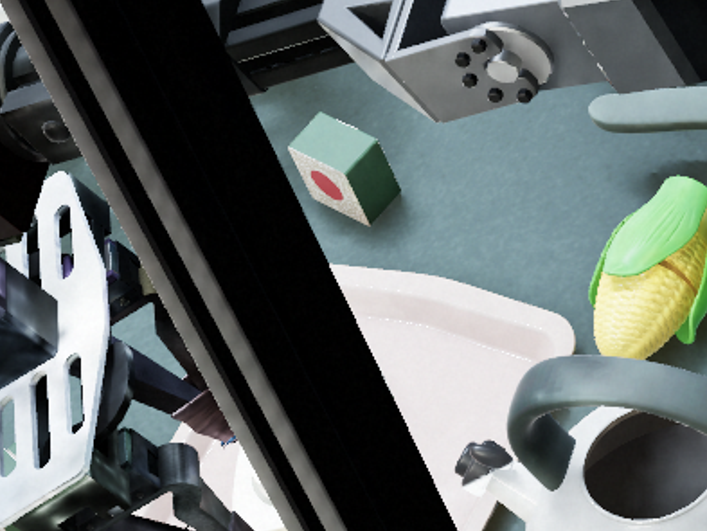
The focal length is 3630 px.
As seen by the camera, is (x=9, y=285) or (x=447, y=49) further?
(x=9, y=285)

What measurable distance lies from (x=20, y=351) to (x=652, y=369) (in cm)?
23.0

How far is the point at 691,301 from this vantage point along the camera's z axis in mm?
1460

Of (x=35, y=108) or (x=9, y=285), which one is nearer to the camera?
(x=35, y=108)

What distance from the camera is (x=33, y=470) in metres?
1.227

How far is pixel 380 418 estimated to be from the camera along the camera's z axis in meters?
0.599

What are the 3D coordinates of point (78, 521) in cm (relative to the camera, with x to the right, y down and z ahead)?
(-9.5, 8.8, 125.2)

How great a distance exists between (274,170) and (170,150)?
0.025m

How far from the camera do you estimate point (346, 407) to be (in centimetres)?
59.9

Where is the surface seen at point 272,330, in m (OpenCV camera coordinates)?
(-0.013, 0.010, 0.569)

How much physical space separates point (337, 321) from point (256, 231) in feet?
0.080

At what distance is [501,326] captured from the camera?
4.894 feet

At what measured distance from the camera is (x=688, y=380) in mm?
1308

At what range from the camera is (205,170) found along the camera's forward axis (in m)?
0.553

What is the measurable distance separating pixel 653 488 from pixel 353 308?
0.589 feet

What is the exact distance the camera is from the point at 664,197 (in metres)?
1.468

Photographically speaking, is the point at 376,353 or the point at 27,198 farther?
the point at 376,353
